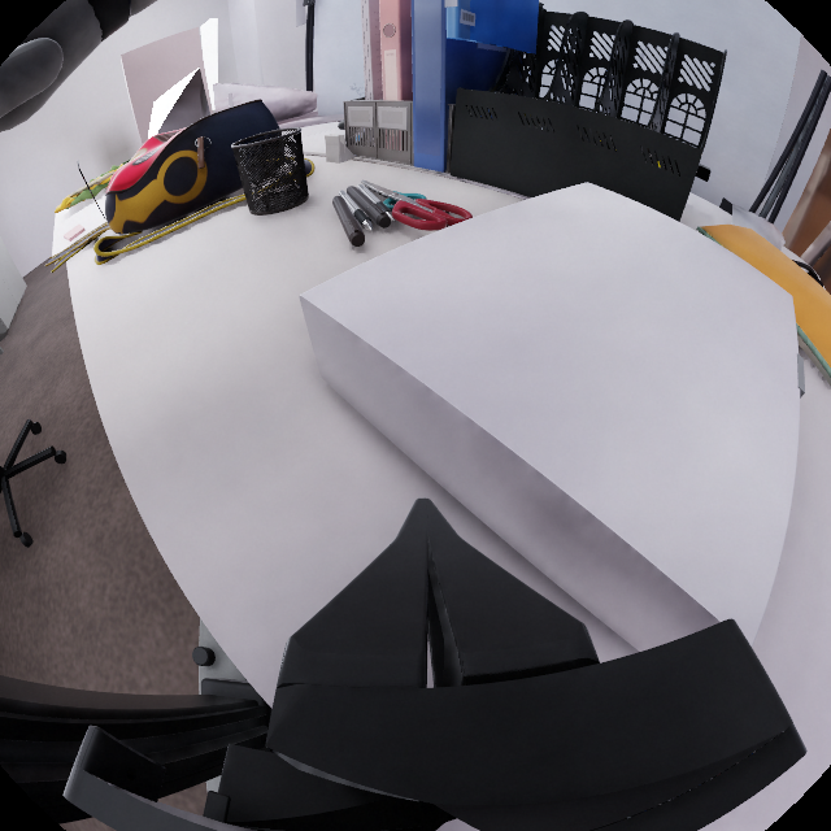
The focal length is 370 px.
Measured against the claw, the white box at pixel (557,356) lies right.
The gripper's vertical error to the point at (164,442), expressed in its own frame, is 18 mm down.
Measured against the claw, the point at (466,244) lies right.
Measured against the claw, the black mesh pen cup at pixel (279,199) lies left.
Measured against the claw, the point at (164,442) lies left.
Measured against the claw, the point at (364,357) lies left.
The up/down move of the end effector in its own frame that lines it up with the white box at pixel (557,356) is 41 mm up.
